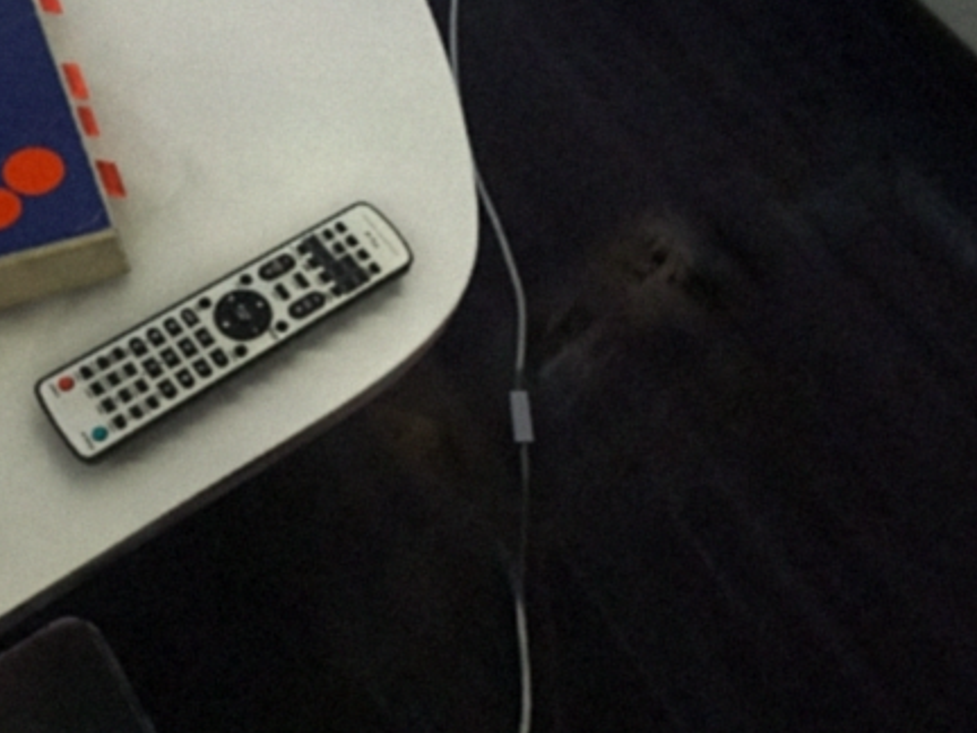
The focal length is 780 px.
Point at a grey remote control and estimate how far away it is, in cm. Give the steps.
Position in the image: (78, 394)
Endpoints: (56, 430), (391, 223)
Span in pixels = sqrt((391 - 56)^2 + (430 - 223)^2) = 394 px
Real span: about 20.4 cm
Depth = focal length * real span / span in pixels = 780 * 20.4 / 394 = 40.4 cm
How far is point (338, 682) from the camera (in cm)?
105.0
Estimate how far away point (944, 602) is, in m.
1.229
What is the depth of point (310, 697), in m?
1.037
